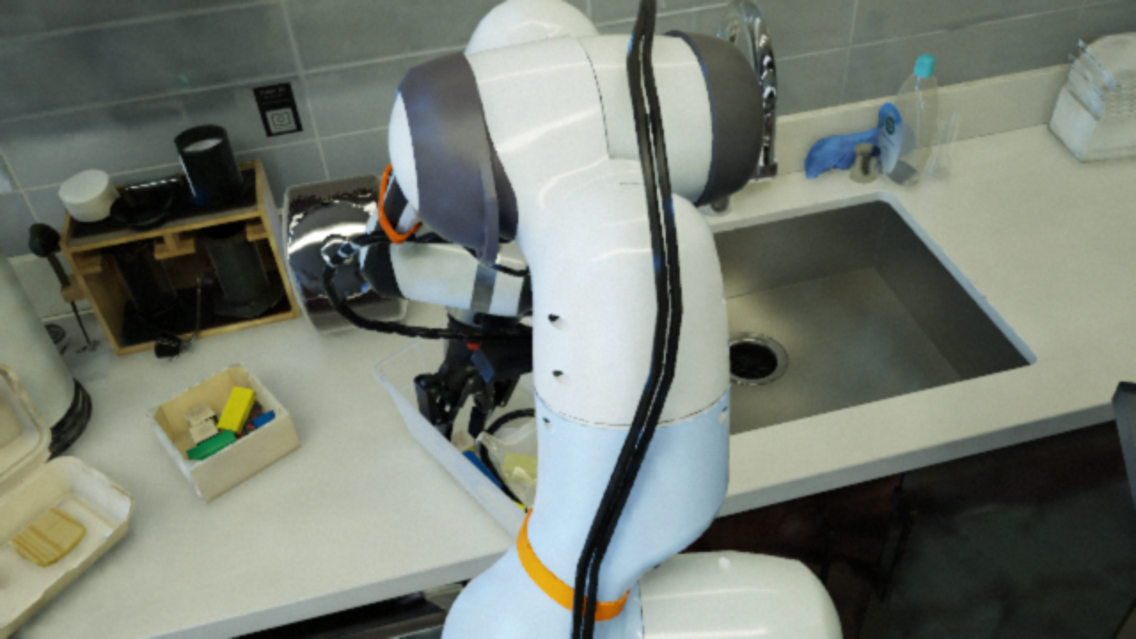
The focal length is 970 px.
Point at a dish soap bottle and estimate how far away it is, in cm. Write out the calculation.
Position in the image: (899, 160)
Edge pixels: (901, 186), (912, 74)
Size in pixels = sqrt((912 - 901)**2 + (186 - 74)**2) = 113 px
Actual size ~ 17.9 cm
Depth = focal length * actual size / size in pixels = 970 * 17.9 / 113 = 153.7 cm
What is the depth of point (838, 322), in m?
1.56
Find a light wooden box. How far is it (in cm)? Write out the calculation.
Position in the image: (174, 428)
Edge pixels: (172, 459), (274, 398)
Size in pixels = sqrt((274 - 172)**2 + (459 - 398)**2) = 119 px
Actual size ~ 13.9 cm
Depth = focal length * actual size / size in pixels = 970 * 13.9 / 119 = 113.3 cm
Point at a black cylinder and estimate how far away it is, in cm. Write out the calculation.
Position in the image: (208, 180)
Edge pixels: (202, 126), (221, 205)
Size in pixels = sqrt((221 - 202)**2 + (205 - 126)**2) = 81 px
Actual size ~ 10.7 cm
Depth = focal length * actual size / size in pixels = 970 * 10.7 / 81 = 128.1 cm
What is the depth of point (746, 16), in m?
1.20
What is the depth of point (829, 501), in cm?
121.9
